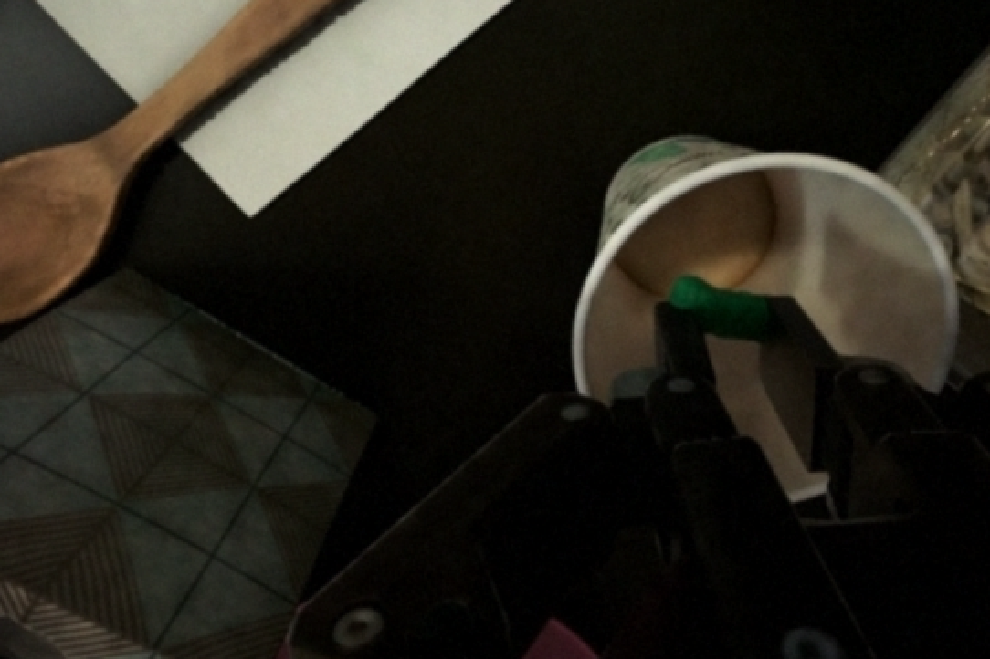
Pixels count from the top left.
Q: how much further does the gripper need to advance to be level with the brown wooden spoon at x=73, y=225
I need it in cm.
A: approx. 9.9 centimetres
Q: Estimate depth: the clear container at x=956, y=132. I need it in cm.
A: approx. 20.5 centimetres
Q: From the wrist camera, does the clear container at x=956, y=132 show up left or right of the gripper?
A: right
Q: Operator check: the brown wooden spoon left or right of TCP?
A: left
